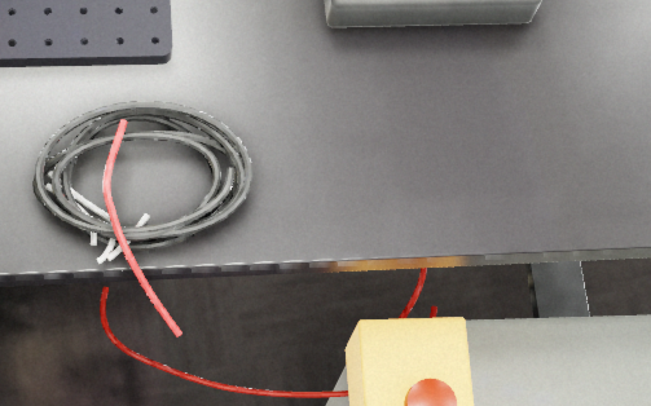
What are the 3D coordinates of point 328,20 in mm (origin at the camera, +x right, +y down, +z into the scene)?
(2, -137, 1009)

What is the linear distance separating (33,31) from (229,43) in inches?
5.62

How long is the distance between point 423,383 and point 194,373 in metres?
0.630

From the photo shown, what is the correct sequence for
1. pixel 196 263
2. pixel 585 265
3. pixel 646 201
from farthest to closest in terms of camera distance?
pixel 585 265 > pixel 646 201 > pixel 196 263

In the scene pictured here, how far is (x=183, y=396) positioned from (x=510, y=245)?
763 millimetres

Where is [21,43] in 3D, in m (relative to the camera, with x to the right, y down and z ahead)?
(-0.218, -0.114, 0.967)

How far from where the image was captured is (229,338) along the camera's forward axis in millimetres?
1674

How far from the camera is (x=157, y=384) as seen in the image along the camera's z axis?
1.640 metres

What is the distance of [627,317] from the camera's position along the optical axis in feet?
4.023

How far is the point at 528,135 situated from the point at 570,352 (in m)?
0.280

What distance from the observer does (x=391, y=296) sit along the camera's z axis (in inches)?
67.75

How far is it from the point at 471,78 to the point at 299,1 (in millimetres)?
142

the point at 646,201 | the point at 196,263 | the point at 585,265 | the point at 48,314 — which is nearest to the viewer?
the point at 196,263

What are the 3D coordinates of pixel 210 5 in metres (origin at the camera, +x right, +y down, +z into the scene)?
(-0.086, -0.148, 1.013)

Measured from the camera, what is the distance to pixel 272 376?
1.662 meters

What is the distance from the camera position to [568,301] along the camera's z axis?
1.663 m

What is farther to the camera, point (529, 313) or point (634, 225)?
point (529, 313)

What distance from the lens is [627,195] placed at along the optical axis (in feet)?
3.269

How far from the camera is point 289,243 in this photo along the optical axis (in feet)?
3.112

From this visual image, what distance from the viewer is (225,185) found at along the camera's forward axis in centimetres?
93.1

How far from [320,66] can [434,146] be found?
4.09 inches

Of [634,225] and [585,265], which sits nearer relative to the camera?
[634,225]
